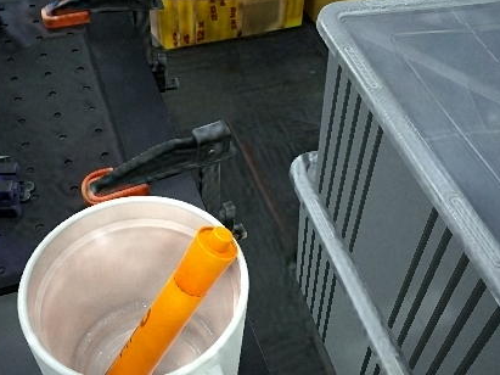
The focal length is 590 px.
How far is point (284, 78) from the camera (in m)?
1.732
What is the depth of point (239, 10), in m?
1.756
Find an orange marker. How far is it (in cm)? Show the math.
Pixel: (177, 311)
Edges: (139, 322), (172, 344)
Span in the image = sqrt((172 - 139)^2 + (344 - 322)^2) = 40 px
Physical span: about 1.7 cm
Distance from the camera = focal length * physical span / span in the image = 590 * 1.7 / 40 = 25.1 cm
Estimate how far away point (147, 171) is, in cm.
38.8
